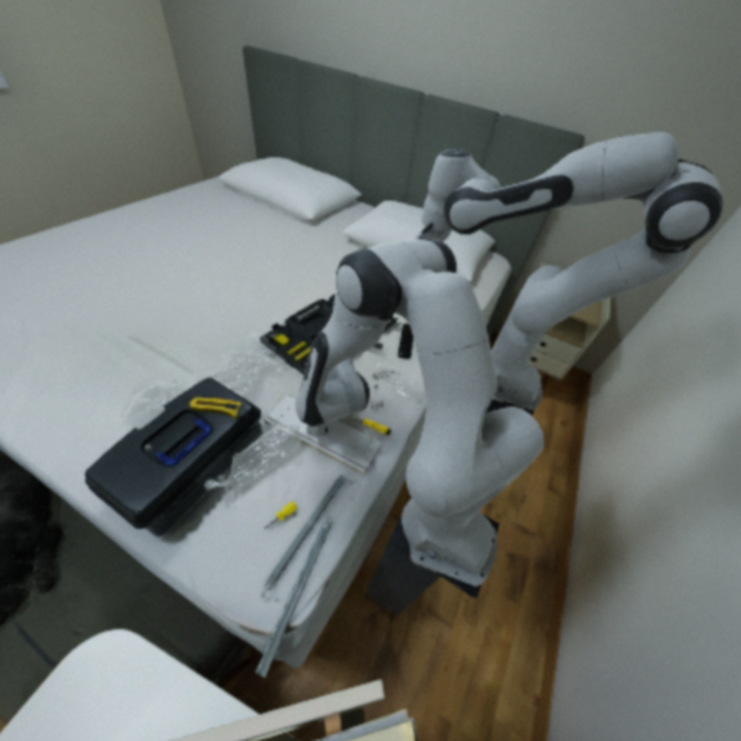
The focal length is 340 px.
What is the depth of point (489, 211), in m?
0.731
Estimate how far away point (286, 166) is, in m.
2.073
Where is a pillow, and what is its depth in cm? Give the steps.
Position in the image: (308, 193)
Endpoints: (236, 167), (340, 205)
Apparent size = sqrt((340 - 236)^2 + (205 - 167)^2) = 111 px
Physical size ≈ 65.9 cm
Distance = focal length * physical size / apparent size = 340 * 65.9 / 111 = 201.9 cm
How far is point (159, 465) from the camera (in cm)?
78.3
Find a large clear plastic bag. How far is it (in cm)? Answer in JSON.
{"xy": [256, 459], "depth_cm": 90.0}
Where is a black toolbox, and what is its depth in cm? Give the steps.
Position in the image: (204, 440)
Endpoints: (148, 423), (206, 481)
Apparent size = sqrt((206 - 148)^2 + (481 - 423)^2) = 82 px
Physical size ≈ 20.3 cm
Distance = focal length * physical size / apparent size = 340 * 20.3 / 82 = 84.2 cm
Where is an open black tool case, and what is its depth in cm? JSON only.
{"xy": [296, 330], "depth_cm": 129.9}
